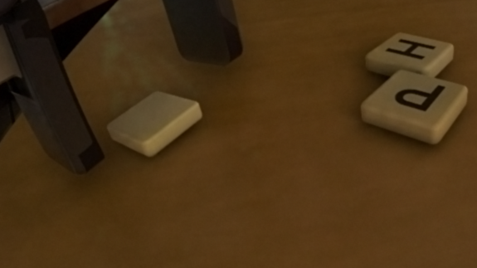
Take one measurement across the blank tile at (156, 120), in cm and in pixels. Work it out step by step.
Actual span ≈ 2.0 cm
Edges: (124, 145), (185, 98)
Span in the image = sqrt((185 - 124)^2 + (145 - 98)^2) = 77 px
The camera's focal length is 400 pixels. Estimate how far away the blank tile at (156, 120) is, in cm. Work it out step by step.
Distance from the camera = focal length * actual span / span in the image = 400 * 2.0 / 77 = 10.4 cm
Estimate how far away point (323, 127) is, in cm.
8.9
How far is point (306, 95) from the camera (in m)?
0.102
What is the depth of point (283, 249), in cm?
6.3
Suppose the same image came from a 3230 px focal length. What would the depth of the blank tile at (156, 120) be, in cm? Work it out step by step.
Distance from the camera = focal length * actual span / span in the image = 3230 * 2.0 / 77 = 83.9 cm
